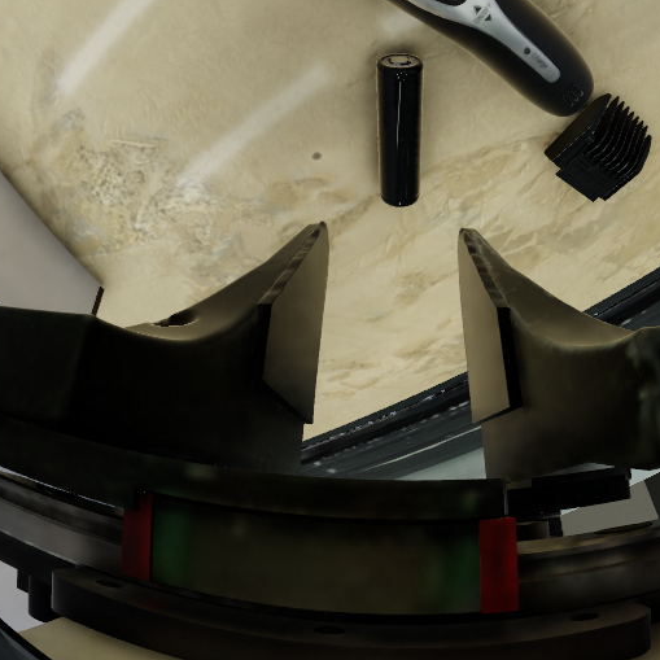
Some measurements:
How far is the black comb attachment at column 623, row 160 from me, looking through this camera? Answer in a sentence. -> The black comb attachment at column 623, row 160 sits about 18.2 centimetres away.
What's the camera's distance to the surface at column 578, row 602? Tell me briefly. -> Estimated at 3.2 centimetres.
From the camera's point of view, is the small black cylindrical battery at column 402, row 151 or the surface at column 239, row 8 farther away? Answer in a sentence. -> The small black cylindrical battery at column 402, row 151 is the farther one.
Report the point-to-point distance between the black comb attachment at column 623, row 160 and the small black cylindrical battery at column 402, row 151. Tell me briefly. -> Somewhere around 11.2 centimetres.
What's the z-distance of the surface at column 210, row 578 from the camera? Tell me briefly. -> 3.4 centimetres or so.
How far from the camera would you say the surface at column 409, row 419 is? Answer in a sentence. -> I'd estimate 42.3 centimetres.
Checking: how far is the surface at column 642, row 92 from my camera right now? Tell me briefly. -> Depth: 16.5 centimetres.
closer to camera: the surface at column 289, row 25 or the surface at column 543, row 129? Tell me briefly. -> The surface at column 289, row 25, it seems.
